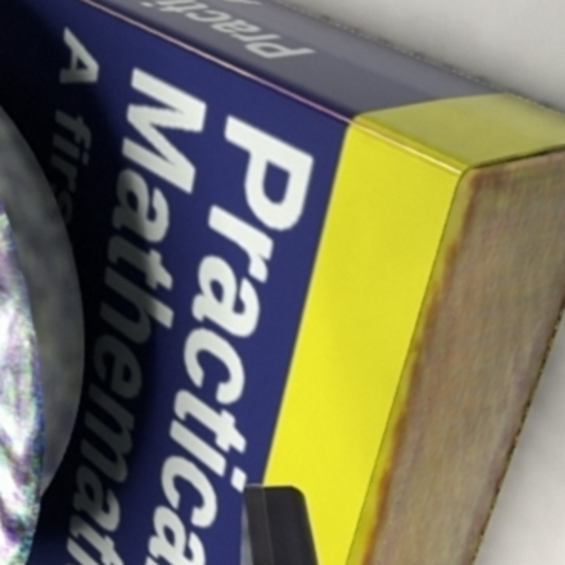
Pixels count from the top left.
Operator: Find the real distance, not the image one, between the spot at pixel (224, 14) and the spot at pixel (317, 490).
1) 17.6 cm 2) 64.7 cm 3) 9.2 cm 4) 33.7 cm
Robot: 3) 9.2 cm
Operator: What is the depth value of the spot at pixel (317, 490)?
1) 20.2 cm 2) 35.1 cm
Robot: 1) 20.2 cm
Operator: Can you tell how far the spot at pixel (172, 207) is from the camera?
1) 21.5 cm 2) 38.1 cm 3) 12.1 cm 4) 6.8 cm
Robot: 1) 21.5 cm
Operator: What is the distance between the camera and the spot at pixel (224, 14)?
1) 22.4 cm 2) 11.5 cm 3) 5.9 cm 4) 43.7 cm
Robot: 1) 22.4 cm
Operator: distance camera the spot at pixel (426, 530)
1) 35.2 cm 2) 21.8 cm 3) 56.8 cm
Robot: 2) 21.8 cm
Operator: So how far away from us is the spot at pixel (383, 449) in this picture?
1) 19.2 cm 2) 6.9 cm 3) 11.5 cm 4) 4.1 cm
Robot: 1) 19.2 cm
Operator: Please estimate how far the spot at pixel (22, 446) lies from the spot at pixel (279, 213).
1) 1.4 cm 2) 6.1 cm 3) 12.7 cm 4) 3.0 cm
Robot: 2) 6.1 cm
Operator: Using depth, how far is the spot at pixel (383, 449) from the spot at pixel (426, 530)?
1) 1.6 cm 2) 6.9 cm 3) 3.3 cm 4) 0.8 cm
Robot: 3) 3.3 cm
